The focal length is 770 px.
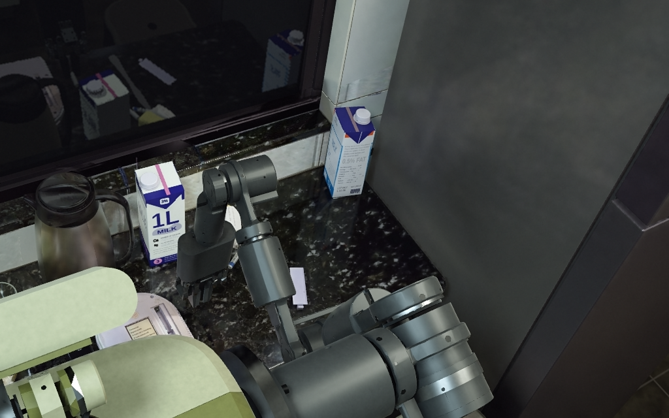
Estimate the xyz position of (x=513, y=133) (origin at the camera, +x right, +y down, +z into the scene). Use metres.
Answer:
(0.322, -0.136, 1.380)

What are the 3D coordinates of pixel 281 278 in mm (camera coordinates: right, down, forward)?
(-78, 102, 1125)

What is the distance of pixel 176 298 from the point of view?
151.5cm

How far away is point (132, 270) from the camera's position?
5.069ft

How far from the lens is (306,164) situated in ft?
5.844

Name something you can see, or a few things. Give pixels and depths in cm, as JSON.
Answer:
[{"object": "steel thermos jug", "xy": [59, 244], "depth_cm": 135.1}]

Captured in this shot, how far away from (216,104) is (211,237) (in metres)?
0.458

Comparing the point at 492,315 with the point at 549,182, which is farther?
the point at 492,315

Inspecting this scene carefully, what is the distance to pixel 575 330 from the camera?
1400 millimetres

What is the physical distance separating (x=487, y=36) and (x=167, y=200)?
0.655 m

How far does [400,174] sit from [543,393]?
1.862 feet

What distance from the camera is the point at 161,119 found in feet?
5.054

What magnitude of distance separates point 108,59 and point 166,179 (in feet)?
0.795

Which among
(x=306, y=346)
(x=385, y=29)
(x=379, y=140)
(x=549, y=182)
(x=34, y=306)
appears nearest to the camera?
(x=34, y=306)

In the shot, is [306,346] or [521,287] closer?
[306,346]

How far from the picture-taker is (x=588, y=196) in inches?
49.91

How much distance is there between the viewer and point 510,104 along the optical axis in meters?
1.364

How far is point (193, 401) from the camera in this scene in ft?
2.180
